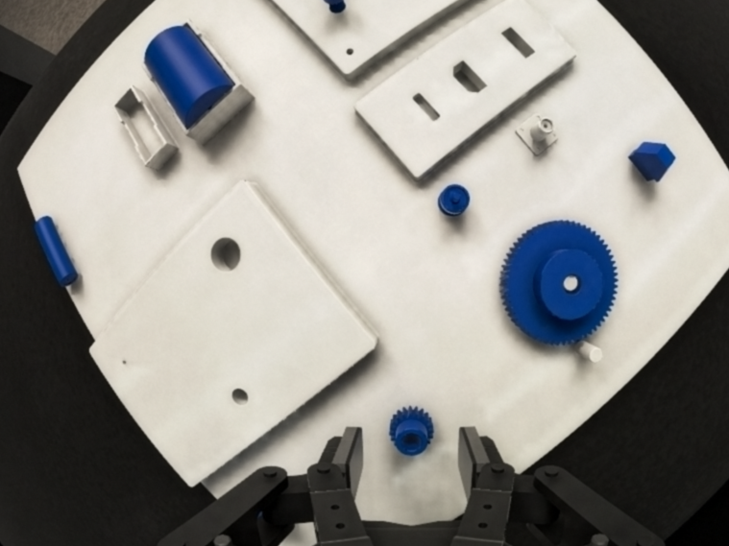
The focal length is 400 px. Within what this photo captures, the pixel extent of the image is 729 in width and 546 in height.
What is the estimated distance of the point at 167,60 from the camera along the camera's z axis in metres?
0.170

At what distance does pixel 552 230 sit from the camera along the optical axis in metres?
0.175

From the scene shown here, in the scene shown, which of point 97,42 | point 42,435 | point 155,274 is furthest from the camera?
point 42,435

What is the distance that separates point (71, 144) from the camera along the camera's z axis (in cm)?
21.7

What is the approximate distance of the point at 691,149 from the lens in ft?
0.558

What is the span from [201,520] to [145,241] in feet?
0.550

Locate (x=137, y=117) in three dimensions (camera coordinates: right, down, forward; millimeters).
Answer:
(-145, -94, 209)

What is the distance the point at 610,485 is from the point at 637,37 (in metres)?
0.287

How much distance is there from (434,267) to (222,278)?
0.106m

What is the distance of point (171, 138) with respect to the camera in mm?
205

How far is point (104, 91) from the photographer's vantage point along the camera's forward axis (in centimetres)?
21.3

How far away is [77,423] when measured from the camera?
9.24 inches

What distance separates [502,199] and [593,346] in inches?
3.43

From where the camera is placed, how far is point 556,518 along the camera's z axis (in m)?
0.110

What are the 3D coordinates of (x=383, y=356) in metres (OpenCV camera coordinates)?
(0.009, 0.042, 0.197)

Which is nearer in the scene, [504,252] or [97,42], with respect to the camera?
[504,252]

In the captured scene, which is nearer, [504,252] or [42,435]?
[504,252]
